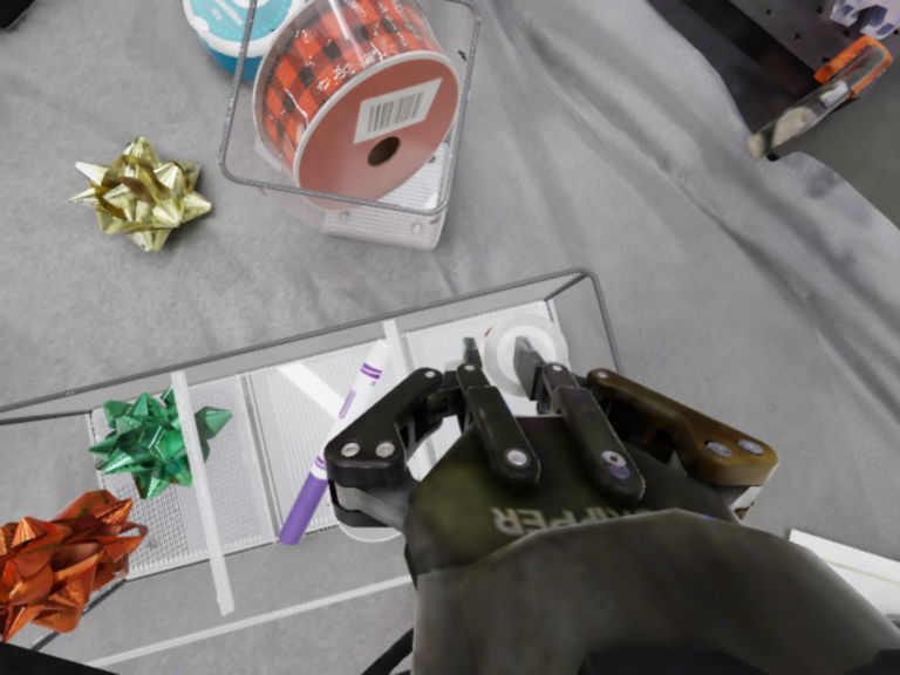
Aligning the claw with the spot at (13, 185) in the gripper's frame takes 13.0 inches left and 3.9 inches up.
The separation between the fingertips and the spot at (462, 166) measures 5.3 inches.
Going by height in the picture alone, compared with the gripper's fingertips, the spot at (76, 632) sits lower.
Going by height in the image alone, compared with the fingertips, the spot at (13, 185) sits higher.
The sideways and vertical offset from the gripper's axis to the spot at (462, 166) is 0.7 inches left and 4.4 inches up.
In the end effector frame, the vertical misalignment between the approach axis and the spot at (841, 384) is 1.3 inches down.
